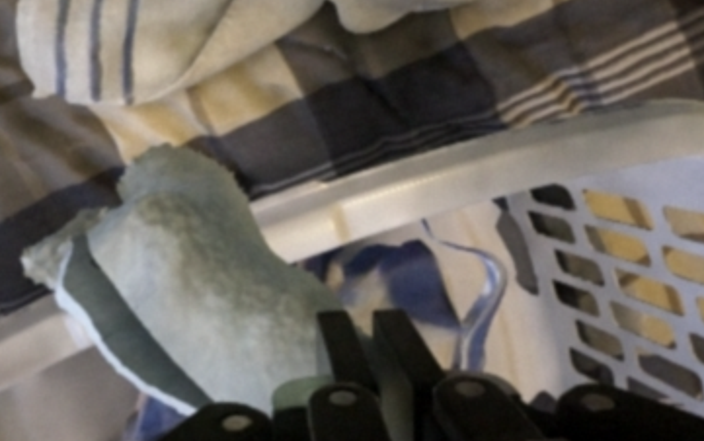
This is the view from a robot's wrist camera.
> Please report the distance between the lens and pixel 75,233. (Unit: cm)
21.0 cm
> How far does pixel 574,223 lie from the point of view of this shot, in cm?
56.7 cm
> From the camera, how far is pixel 693,38, in cm?
60.4 cm
> Is pixel 334,400 less than 20 cm out from the lens?
yes
> I need to know: is pixel 396,387 over 34 cm from the camera?
no
> Tell me if pixel 394,57 is beyond 70 cm from the camera.
no
> Pixel 34,233 is how far from the camera, in cm?
52.1 cm
